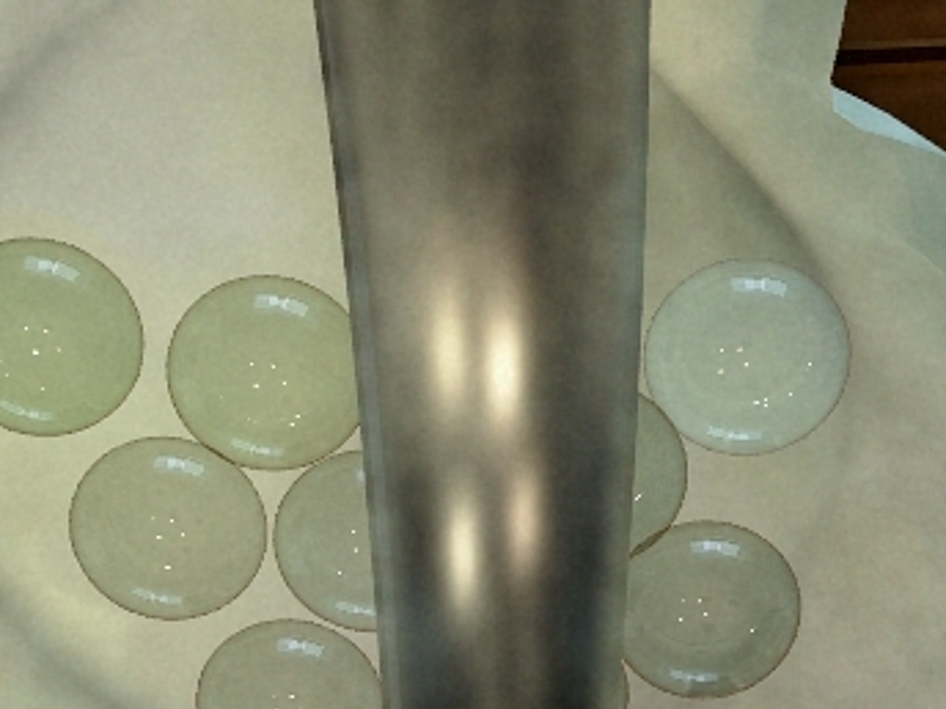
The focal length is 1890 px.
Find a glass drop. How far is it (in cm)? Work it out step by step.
Position in the image: (746, 372)
Edges: (675, 428), (820, 283)
Size in the image = √((820 - 675)² + (428 - 283)²) = 205 px
Actual size ≈ 1.8 cm
Distance = focal length × actual size / size in the image = 1890 × 1.8 / 205 = 16.6 cm
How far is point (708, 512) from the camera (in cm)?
17.8
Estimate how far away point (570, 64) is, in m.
0.064
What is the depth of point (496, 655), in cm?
7.1
